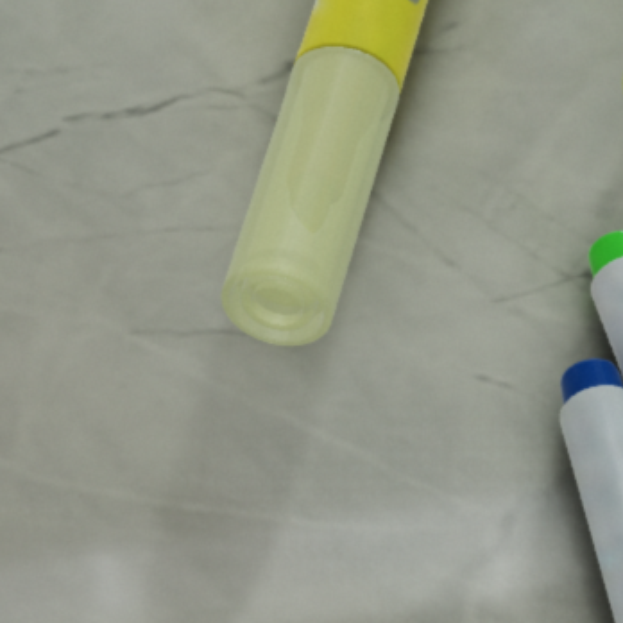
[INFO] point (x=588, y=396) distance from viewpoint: 45 cm
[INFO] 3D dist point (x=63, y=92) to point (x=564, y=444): 9 cm
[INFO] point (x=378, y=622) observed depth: 43 cm
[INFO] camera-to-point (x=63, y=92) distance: 49 cm
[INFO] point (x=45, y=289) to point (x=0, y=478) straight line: 3 cm
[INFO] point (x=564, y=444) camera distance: 45 cm
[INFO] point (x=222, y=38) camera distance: 50 cm
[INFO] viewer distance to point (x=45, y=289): 47 cm
